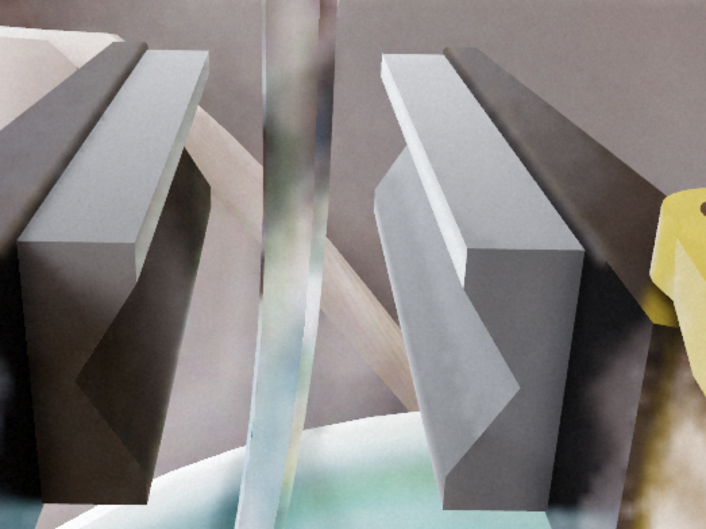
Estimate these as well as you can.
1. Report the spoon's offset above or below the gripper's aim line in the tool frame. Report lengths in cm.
up 1.2 centimetres
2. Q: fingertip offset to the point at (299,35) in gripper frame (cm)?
right 0.1 centimetres / up 1.1 centimetres / forward 0.6 centimetres
